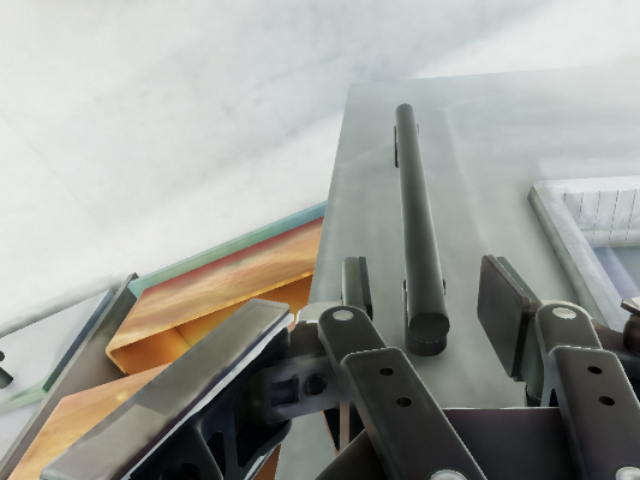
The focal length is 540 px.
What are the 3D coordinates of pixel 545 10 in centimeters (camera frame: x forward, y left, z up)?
(50.0, -21.1, 21.5)

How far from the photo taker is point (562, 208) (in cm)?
25.1

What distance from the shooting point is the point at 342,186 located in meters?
0.317

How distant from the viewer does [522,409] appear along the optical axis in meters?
0.096

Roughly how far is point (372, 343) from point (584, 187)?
0.201 metres

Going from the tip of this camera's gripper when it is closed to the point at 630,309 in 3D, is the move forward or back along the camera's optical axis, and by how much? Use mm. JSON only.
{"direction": "back", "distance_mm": 51}

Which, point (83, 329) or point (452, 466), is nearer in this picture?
point (452, 466)

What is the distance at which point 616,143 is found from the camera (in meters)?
0.327

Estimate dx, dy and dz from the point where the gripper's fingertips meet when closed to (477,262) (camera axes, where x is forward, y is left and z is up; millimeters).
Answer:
(65, -37, 4)

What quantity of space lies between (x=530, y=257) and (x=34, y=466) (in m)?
0.414

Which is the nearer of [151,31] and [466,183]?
[466,183]

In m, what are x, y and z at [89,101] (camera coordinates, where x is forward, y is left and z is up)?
(0.593, 0.246, 0.148)

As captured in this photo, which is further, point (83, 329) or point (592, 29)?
point (83, 329)

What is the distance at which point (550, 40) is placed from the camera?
513 millimetres

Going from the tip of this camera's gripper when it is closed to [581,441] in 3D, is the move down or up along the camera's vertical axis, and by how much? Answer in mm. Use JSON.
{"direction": "down", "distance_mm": 17}

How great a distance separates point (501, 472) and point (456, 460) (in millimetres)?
11

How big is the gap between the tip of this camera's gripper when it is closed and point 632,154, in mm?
215

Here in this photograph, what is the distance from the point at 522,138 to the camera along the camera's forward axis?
349mm

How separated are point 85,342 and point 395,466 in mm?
590

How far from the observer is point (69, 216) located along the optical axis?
0.673 metres

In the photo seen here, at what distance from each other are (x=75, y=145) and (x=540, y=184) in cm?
52.6

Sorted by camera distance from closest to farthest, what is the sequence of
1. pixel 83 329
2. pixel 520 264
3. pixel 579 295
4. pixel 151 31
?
1. pixel 579 295
2. pixel 520 264
3. pixel 151 31
4. pixel 83 329

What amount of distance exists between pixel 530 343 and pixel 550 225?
0.129 meters

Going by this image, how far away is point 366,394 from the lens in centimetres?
9.1

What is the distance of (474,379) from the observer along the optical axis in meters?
0.179

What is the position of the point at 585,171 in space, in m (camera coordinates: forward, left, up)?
(0.300, -0.149, 0.039)

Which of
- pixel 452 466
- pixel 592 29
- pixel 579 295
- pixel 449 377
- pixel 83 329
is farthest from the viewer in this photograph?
pixel 83 329
